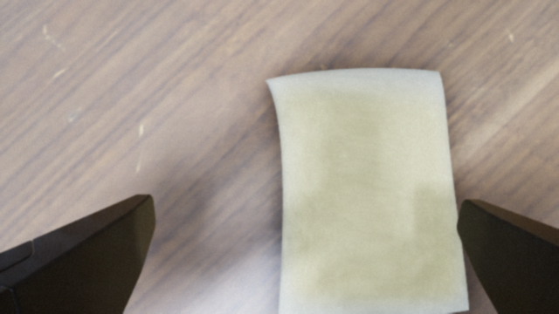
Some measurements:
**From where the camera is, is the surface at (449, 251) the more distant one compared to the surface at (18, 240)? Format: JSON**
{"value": false}

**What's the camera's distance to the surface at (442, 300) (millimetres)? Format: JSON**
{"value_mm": 157}

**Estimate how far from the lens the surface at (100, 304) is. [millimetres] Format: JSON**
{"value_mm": 80}

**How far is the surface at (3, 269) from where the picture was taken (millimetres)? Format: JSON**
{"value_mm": 62}

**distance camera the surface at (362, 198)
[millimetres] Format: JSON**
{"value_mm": 158}

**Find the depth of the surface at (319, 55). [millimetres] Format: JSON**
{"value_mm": 191}

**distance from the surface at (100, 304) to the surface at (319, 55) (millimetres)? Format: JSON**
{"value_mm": 149}

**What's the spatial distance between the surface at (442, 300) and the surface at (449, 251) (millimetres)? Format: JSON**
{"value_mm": 20}

